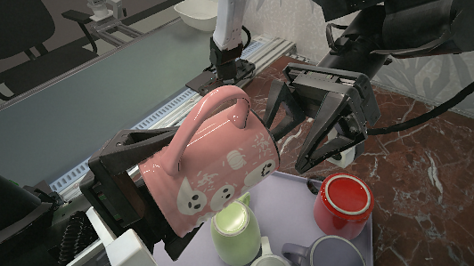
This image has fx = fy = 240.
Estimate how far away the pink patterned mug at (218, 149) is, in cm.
21.1
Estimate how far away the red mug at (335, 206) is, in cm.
40.0
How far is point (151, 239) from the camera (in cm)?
25.8
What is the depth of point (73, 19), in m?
1.503
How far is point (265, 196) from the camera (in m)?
0.499
